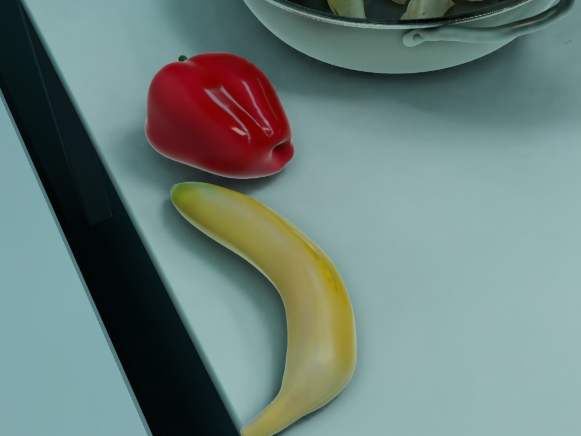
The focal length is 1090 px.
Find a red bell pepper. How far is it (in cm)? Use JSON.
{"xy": [218, 110], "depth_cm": 65.7}
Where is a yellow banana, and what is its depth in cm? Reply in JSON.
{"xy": [239, 222], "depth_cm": 63.2}
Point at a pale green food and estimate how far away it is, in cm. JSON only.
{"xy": [345, 4], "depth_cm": 78.6}
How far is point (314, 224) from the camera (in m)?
0.669
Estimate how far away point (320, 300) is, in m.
0.585
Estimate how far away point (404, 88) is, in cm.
74.7
